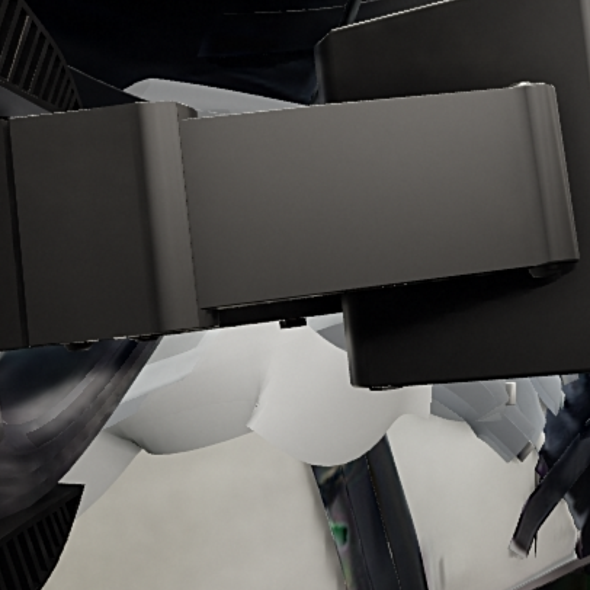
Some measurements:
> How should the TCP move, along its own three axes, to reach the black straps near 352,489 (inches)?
The hand-frame displacement from the fingertips to the black straps near 352,489 is 1.3 in right, 4.9 in down and 10.9 in forward.
